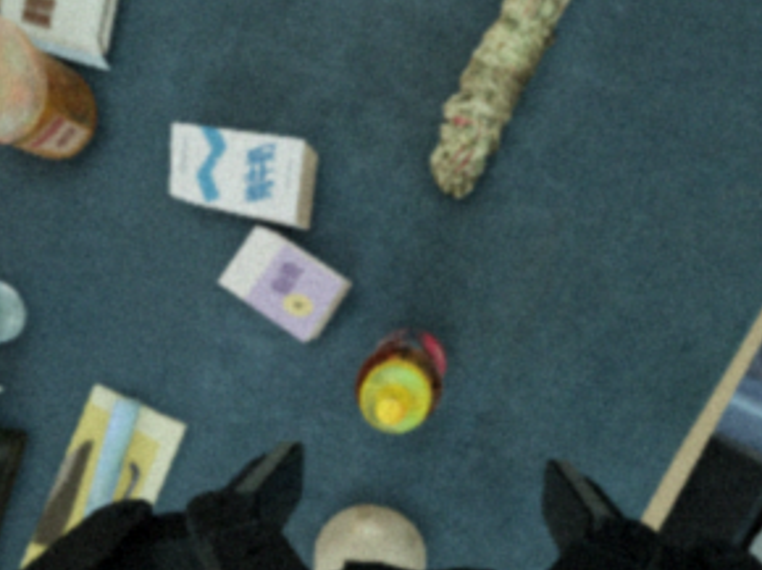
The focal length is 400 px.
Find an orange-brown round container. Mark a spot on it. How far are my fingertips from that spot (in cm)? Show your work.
Where the fingertips would meet: at (423, 473), depth ≈ 14.9 cm
Orange-brown round container: at (69, 114), depth ≈ 33.5 cm
Ahead = object depth − fingertip depth = 33.5 − 14.9 = 18.6 cm
Right of the fingertips ≈ -29.3 cm
Down from the fingertips ≈ -23.5 cm
Total distance = √(ahead² + right² + down²) = √(18.6² + (-29.3)² + (-23.5)²) = 41.9 cm
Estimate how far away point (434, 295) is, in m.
0.375
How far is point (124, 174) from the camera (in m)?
0.369
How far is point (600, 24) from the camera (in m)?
0.341
